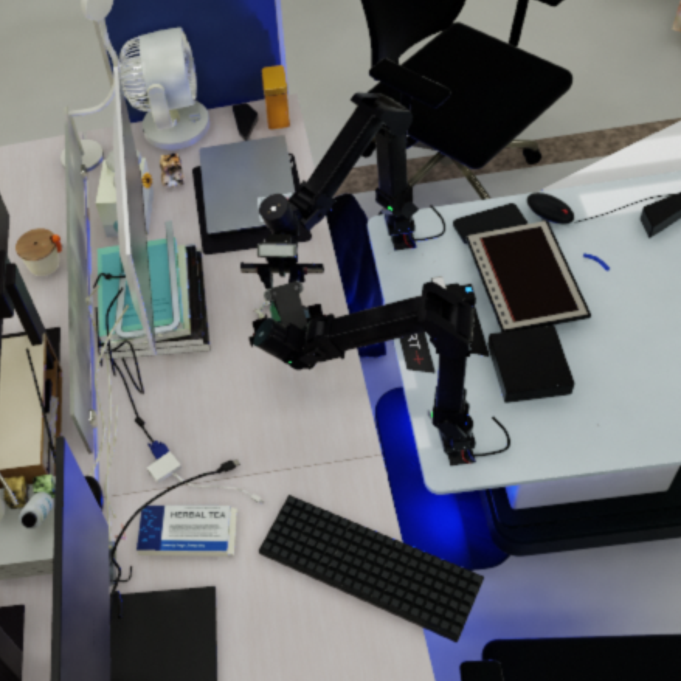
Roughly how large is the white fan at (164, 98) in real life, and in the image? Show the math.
Actual size: about 30.4 cm
Opposite edges: (147, 34), (178, 148)
Size in pixels = sqrt((178 - 147)^2 + (148 - 34)^2) = 118 px
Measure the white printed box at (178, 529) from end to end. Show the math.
Actual size: about 19.3 cm
Opposite edges: (139, 529), (235, 531)
Size in pixels = sqrt((235 - 139)^2 + (531 - 529)^2) = 96 px
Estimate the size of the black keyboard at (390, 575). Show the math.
Actual size: about 40.4 cm
Opposite edges: (271, 524), (471, 610)
Size in pixels = sqrt((471 - 271)^2 + (610 - 524)^2) = 218 px
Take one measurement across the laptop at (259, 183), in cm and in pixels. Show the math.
Actual size: about 22.9 cm
Opposite edges: (203, 192), (293, 179)
Size in pixels = sqrt((293 - 203)^2 + (192 - 179)^2) = 91 px
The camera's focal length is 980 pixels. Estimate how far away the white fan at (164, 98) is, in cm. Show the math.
Distance from the camera = focal length * actual size / size in pixels = 980 * 30.4 / 118 = 252.5 cm
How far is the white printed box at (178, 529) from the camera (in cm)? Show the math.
Distance from the camera = focal length * actual size / size in pixels = 980 * 19.3 / 96 = 197.0 cm
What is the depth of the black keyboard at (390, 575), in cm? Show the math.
Distance from the camera = focal length * actual size / size in pixels = 980 * 40.4 / 218 = 181.6 cm
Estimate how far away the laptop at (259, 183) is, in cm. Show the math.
Distance from the camera = focal length * actual size / size in pixels = 980 * 22.9 / 91 = 246.6 cm
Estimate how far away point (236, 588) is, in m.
1.89
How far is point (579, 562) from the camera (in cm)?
259.0
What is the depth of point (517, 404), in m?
2.10
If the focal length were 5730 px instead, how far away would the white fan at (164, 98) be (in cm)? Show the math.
Distance from the camera = focal length * actual size / size in pixels = 5730 * 30.4 / 118 = 1476.2 cm
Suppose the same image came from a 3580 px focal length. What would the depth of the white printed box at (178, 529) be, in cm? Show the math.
Distance from the camera = focal length * actual size / size in pixels = 3580 * 19.3 / 96 = 719.7 cm
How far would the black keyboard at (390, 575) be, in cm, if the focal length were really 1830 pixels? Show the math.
Distance from the camera = focal length * actual size / size in pixels = 1830 * 40.4 / 218 = 339.1 cm
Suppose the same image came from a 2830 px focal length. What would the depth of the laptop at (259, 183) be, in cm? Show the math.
Distance from the camera = focal length * actual size / size in pixels = 2830 * 22.9 / 91 = 712.2 cm
